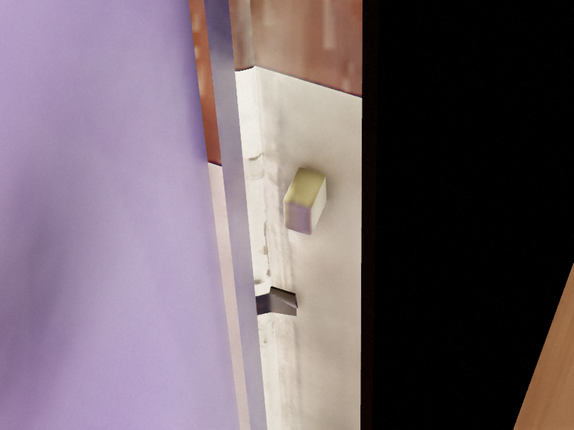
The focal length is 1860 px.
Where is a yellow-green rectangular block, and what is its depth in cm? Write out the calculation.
Position in the image: (299, 213)
Endpoints: (291, 230), (317, 172)
Apparent span = sqrt((317 - 291)^2 + (230 - 172)^2) = 64 px
Actual span: about 2.7 cm
Distance = focal length * actual span / apparent span = 1860 * 2.7 / 64 = 78.5 cm
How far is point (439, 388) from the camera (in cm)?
113.0
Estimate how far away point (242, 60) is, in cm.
70.2
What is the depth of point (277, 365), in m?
0.92
